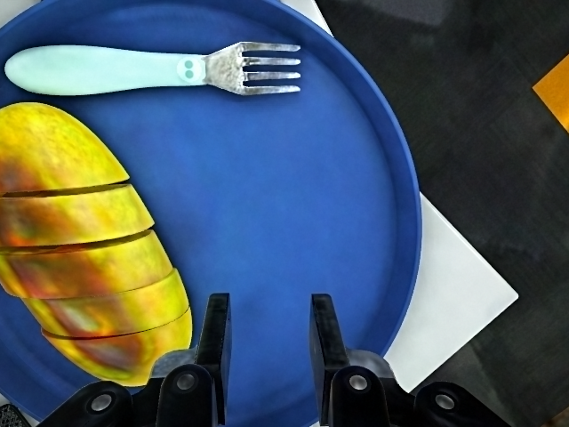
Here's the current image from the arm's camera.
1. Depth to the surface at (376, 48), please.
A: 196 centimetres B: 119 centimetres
B
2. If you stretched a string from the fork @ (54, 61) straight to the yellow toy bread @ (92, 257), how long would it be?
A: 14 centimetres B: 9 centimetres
B
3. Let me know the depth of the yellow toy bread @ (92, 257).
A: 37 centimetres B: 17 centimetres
B
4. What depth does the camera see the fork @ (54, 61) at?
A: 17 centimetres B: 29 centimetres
A
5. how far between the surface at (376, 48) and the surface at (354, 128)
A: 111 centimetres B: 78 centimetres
A
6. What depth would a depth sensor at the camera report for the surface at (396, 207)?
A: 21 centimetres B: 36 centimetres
A
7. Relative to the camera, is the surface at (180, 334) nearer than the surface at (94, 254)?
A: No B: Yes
A
